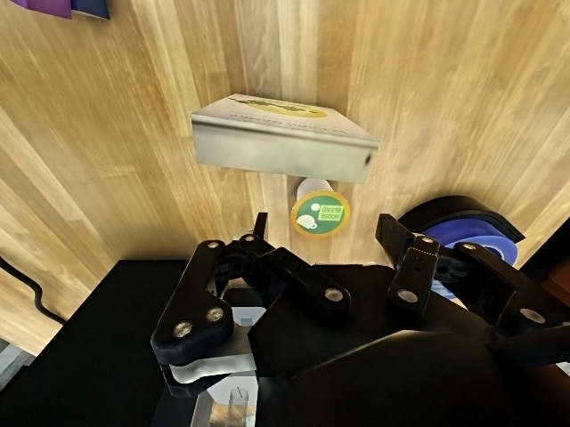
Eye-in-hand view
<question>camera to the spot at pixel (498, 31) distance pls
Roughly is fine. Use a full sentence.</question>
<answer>The picture puts the spot at pixel (498, 31) at a depth of 14 centimetres.</answer>
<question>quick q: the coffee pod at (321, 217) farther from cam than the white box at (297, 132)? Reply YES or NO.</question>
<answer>YES</answer>
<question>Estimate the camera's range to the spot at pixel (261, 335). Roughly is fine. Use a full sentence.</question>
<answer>Looking through the camera, the spot at pixel (261, 335) is about 6 centimetres away.</answer>
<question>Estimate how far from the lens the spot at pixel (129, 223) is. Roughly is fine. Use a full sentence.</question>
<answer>From where the picture was taken, the spot at pixel (129, 223) is about 23 centimetres away.</answer>
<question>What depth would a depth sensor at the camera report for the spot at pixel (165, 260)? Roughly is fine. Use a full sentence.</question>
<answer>In camera coordinates, the spot at pixel (165, 260) has a depth of 27 centimetres.</answer>
